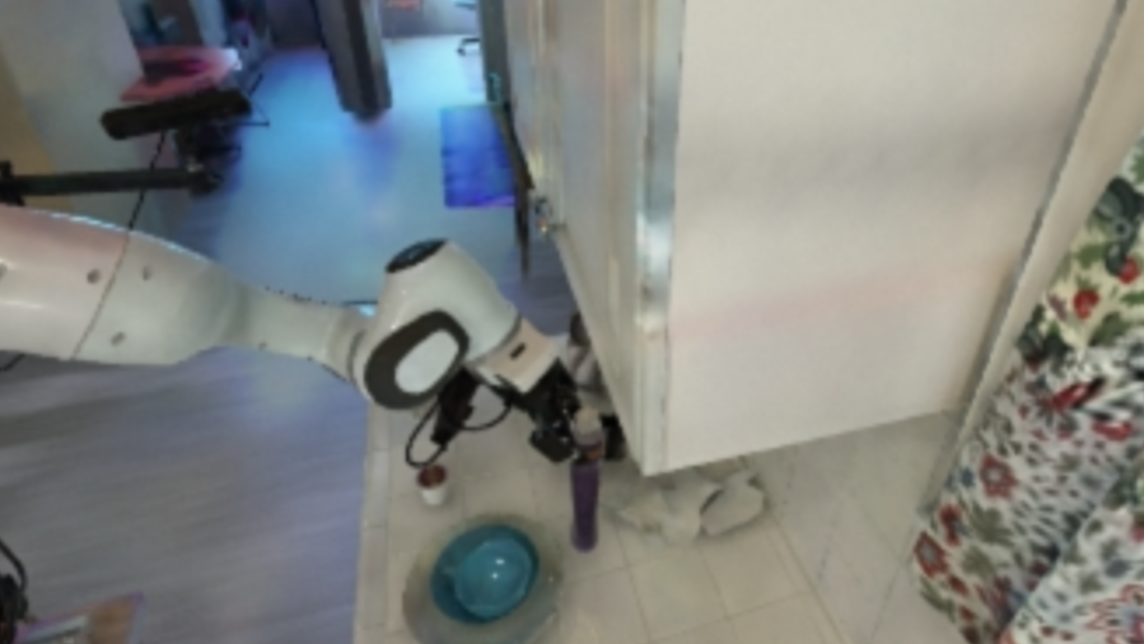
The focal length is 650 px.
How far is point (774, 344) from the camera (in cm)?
49.3
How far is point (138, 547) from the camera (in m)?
1.933
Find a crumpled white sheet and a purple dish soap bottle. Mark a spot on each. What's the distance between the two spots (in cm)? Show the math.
Crumpled white sheet: pixel (725, 509), depth ≈ 103.7 cm
Purple dish soap bottle: pixel (589, 481), depth ≈ 86.9 cm
Offset in the image plane ≈ 22.6 cm
Depth offset = 103.7 - 86.9 = 16.8 cm
Total distance = √(offset in the image plane² + depth offset²) = √(22.6² + 16.8²) = 28.2 cm
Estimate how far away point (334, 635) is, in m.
1.740
